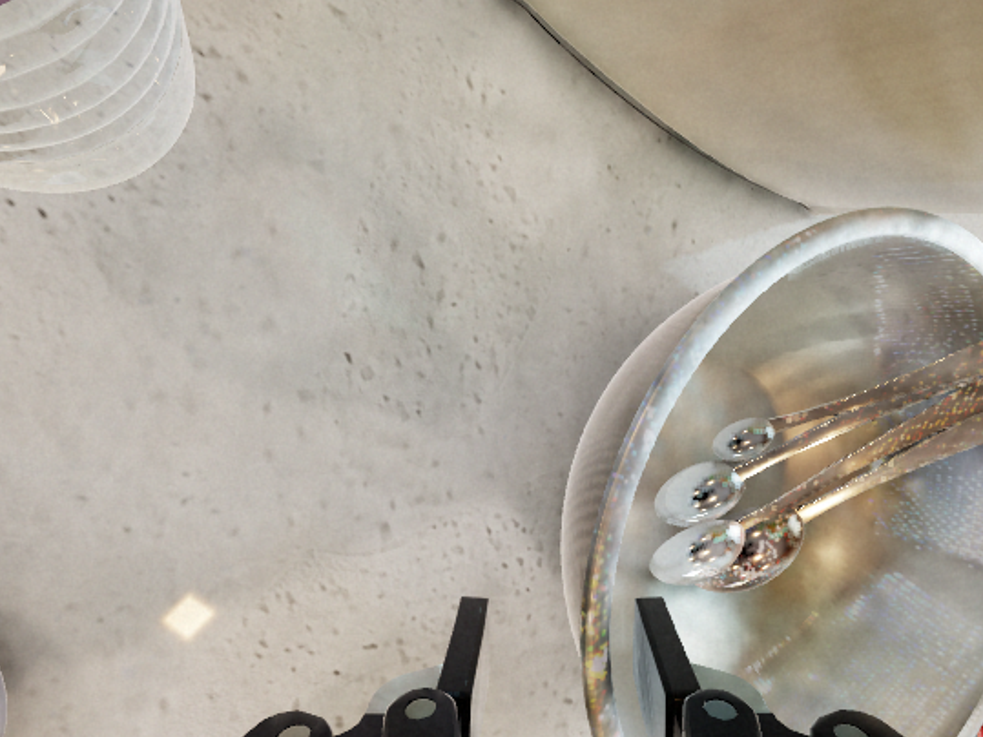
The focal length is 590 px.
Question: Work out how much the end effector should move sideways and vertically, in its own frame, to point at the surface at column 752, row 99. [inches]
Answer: 2.1 inches right, then 5.4 inches up.

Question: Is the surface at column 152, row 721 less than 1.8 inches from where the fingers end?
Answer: No.

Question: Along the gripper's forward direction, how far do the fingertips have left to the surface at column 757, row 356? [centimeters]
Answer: 10.1 centimeters.

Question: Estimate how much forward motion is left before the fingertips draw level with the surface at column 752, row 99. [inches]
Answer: 1.4 inches.

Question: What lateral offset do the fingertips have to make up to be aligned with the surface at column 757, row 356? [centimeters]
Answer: 8.2 centimeters right.

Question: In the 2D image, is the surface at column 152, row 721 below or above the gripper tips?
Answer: Below.

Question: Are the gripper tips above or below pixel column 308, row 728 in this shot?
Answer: Above.

